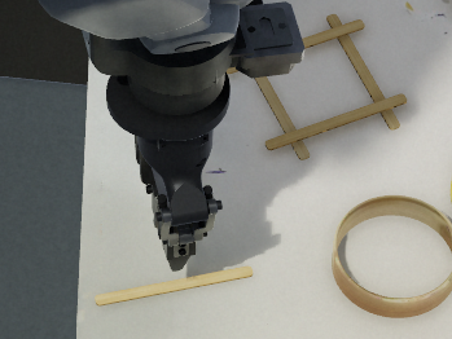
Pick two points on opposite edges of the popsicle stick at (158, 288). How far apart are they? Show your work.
Real span ≈ 11.3 cm
Edge pixels: (94, 301), (252, 270)
Span in pixels = √((252 - 94)² + (301 - 270)²) = 161 px
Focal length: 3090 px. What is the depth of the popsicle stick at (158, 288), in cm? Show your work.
Depth = focal length · real span / span in pixels = 3090 · 11.3 / 161 = 216.9 cm
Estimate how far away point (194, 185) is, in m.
2.013
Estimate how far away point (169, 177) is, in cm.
201.0
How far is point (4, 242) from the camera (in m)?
2.710
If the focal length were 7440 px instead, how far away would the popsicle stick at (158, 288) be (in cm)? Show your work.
Depth = focal length · real span / span in pixels = 7440 · 11.3 / 161 = 522.2 cm
